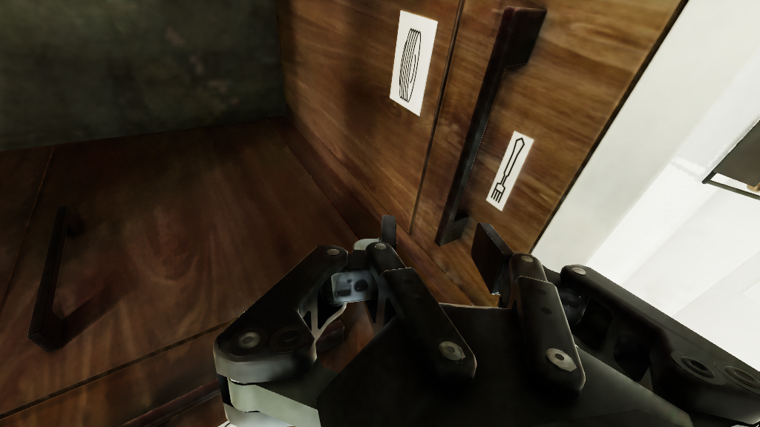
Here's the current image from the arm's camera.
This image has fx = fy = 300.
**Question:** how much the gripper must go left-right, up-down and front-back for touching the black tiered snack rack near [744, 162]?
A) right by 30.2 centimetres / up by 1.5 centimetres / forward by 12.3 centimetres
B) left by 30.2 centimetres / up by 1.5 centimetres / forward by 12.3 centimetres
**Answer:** A) right by 30.2 centimetres / up by 1.5 centimetres / forward by 12.3 centimetres

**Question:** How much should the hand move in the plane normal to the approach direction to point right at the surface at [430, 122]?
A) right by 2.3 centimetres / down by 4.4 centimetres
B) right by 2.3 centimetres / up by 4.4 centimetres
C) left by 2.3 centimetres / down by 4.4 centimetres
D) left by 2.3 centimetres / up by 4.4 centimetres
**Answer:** B) right by 2.3 centimetres / up by 4.4 centimetres

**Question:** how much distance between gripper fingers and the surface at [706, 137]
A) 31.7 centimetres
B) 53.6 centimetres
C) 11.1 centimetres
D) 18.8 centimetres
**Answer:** D) 18.8 centimetres

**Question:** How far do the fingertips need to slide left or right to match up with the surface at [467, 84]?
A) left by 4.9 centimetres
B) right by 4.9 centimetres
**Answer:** B) right by 4.9 centimetres

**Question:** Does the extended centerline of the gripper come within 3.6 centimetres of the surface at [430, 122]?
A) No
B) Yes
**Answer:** A) No

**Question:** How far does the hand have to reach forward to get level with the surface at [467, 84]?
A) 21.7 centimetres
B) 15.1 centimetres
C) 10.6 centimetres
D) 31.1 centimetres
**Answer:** B) 15.1 centimetres

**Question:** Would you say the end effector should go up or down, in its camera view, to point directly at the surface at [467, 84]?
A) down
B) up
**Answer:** B) up

